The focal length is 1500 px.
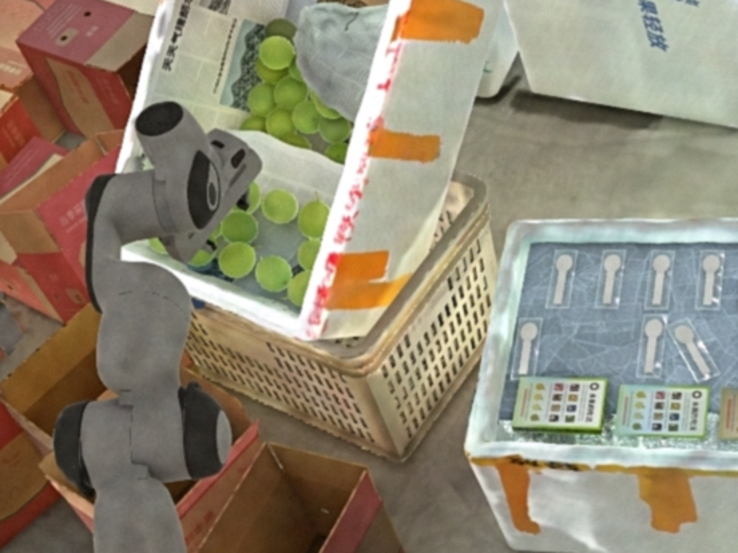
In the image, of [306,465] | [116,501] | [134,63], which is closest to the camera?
[116,501]

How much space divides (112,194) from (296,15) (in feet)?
1.994

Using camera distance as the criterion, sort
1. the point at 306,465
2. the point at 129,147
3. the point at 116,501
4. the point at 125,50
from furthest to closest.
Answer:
the point at 125,50 > the point at 129,147 > the point at 306,465 > the point at 116,501

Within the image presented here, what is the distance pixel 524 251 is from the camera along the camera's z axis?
7.744ft

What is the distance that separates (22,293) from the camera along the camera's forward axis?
289.2cm

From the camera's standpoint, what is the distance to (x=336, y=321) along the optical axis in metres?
2.244

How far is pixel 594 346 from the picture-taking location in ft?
7.239

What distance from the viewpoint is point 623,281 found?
89.46 inches

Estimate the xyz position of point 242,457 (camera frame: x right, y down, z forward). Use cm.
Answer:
(-19.7, 28.3, 235.0)

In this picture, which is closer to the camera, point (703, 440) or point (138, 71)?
point (703, 440)

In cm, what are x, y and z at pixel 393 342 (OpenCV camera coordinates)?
(3.8, 10.1, 229.8)

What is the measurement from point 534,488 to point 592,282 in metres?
0.345

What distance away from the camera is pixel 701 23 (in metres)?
2.600

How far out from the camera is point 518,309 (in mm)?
2287

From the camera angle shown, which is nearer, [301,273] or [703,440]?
[703,440]

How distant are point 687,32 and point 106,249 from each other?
3.809ft

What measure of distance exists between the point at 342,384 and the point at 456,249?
27.7 centimetres

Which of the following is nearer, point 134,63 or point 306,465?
point 306,465

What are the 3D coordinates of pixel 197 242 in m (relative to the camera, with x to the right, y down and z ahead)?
(-0.256, -0.050, 2.266)

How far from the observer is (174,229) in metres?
2.097

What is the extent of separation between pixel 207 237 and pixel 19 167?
30.81 inches

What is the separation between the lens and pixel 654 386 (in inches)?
83.90

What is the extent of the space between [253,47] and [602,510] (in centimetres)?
96.6
